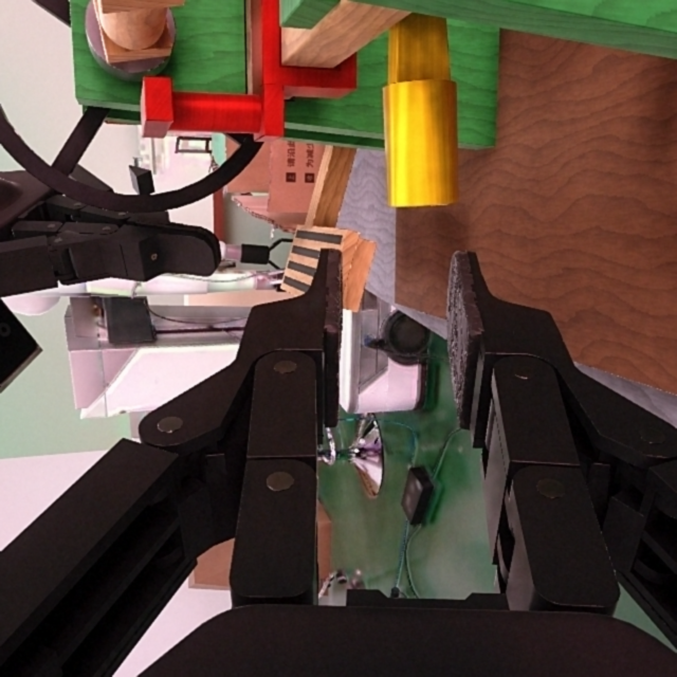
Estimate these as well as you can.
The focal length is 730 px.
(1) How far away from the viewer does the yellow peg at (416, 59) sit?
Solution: 16.6 centimetres
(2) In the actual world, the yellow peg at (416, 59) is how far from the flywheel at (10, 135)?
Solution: 16.8 centimetres
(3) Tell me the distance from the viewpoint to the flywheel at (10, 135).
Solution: 26.4 centimetres
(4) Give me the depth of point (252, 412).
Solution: 10.9 centimetres
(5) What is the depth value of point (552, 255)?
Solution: 25.5 centimetres
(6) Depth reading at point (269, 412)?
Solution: 10.9 centimetres
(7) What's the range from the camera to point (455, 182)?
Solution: 17.3 centimetres
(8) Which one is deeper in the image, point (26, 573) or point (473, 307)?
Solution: point (473, 307)
